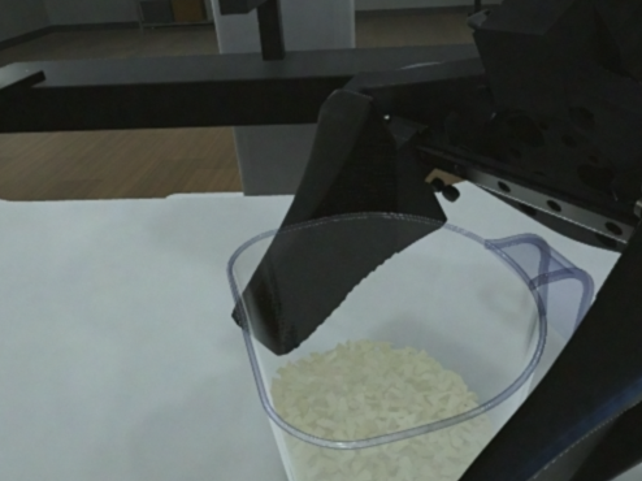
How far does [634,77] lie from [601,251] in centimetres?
20.2

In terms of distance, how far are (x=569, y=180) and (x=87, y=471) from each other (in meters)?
0.18

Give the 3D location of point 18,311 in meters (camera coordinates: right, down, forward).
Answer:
(-0.154, 0.036, 0.267)

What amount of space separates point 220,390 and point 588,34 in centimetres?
17.6

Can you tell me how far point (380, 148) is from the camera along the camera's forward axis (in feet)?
0.47

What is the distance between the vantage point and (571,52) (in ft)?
0.33

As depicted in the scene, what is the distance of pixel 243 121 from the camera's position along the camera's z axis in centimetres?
56.7

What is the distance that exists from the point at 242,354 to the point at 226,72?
16.75 inches

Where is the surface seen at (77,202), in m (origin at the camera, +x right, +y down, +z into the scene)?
(-0.175, -0.027, 0.378)

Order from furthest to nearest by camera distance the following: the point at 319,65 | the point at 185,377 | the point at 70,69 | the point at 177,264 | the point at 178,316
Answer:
the point at 70,69, the point at 319,65, the point at 177,264, the point at 178,316, the point at 185,377

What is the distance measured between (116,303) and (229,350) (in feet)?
0.25

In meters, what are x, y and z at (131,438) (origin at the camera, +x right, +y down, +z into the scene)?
(-0.071, 0.074, 0.192)

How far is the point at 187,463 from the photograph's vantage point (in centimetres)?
18.1

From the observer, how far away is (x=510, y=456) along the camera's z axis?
0.08 metres

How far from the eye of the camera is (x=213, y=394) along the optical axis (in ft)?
0.68

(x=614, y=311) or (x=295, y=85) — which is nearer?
(x=614, y=311)

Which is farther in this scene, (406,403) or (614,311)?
(406,403)

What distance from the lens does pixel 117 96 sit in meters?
0.56

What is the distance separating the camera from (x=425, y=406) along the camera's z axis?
0.13 metres

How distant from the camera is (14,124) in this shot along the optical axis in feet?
1.94

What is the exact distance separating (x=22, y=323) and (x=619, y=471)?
26.2 centimetres

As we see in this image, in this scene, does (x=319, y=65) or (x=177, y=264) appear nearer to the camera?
(x=177, y=264)

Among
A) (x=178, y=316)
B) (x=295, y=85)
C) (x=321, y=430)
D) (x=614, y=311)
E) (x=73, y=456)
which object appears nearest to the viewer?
(x=614, y=311)
